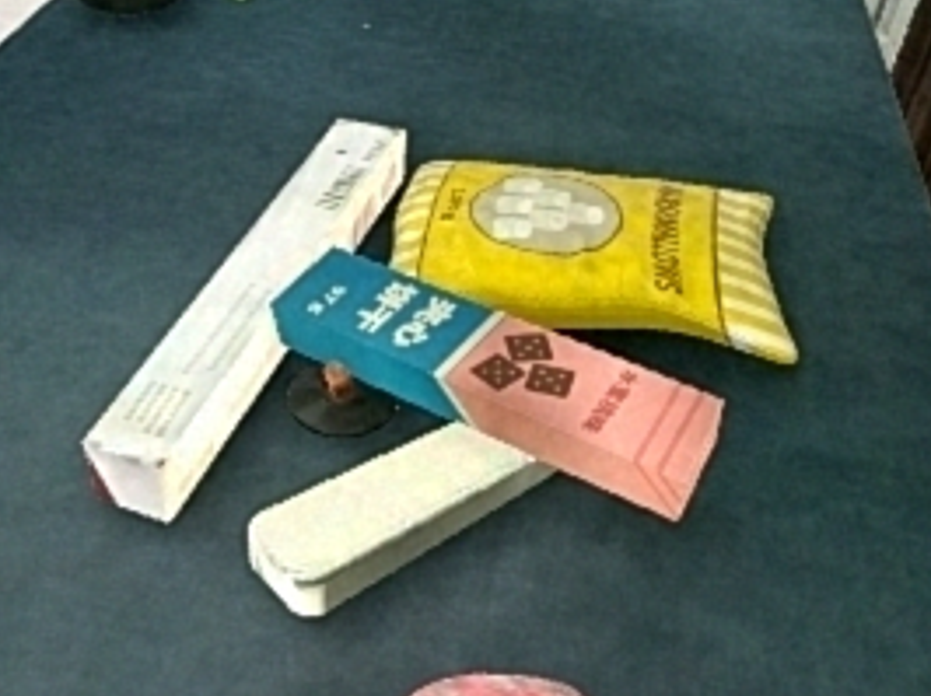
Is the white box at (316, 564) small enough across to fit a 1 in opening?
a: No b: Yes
a
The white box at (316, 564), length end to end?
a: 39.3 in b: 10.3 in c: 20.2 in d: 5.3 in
d
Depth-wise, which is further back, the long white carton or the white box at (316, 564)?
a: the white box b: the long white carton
b
